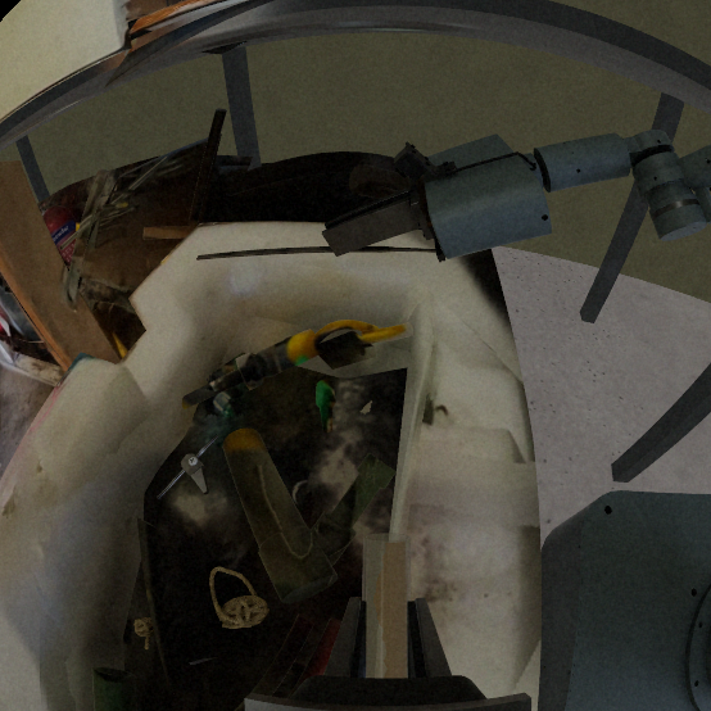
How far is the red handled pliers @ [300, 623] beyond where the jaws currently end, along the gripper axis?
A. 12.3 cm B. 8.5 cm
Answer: B
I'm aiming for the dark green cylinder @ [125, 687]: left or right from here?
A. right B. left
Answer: B
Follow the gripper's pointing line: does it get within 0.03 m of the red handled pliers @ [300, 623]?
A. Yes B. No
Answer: B
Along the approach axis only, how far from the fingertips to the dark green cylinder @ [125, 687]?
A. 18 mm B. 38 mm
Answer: B
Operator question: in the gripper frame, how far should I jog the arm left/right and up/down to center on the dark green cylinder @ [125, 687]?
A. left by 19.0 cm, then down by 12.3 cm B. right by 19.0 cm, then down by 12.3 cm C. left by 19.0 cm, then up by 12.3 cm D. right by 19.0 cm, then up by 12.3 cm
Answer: A
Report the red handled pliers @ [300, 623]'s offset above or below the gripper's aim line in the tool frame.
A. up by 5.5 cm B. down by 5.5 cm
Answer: B
